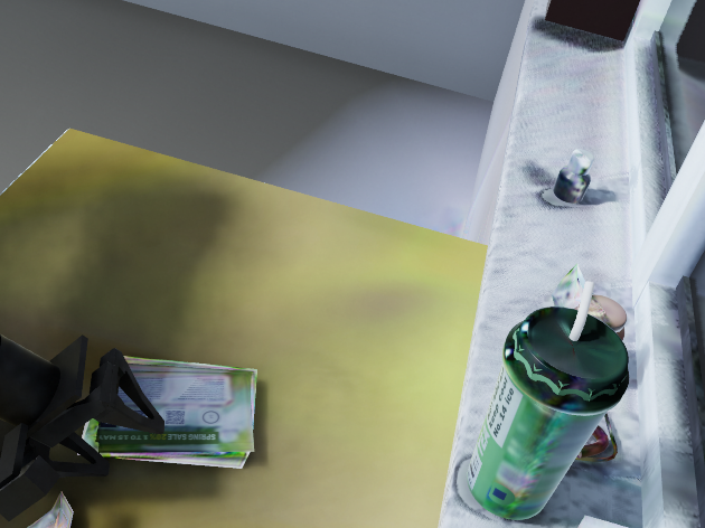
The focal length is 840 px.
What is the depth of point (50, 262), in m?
0.953
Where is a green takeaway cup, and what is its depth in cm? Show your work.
Pixel: (505, 484)
Edge pixels: (481, 430), (567, 471)
Size in the image = √((567 − 481)² + (471 − 430)²) = 95 px
Actual size ≈ 6.2 cm
Depth = focal length × actual size ÷ size in the image = 840 × 6.2 ÷ 95 = 54.8 cm
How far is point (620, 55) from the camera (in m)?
1.258
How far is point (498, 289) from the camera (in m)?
0.782
